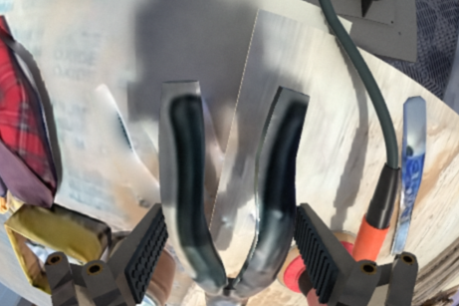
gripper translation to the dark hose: right: 0.09m / up: 0.10m / forward: 0.04m
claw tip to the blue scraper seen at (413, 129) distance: 0.20m
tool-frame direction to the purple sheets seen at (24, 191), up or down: down
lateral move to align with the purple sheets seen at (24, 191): left: 0.25m
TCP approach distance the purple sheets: 0.06m
